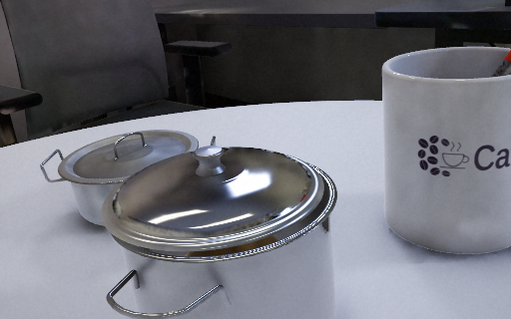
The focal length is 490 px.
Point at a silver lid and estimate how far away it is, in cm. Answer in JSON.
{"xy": [217, 197], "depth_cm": 18.5}
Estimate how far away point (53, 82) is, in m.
1.272
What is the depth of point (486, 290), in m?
0.238
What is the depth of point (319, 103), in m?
0.562
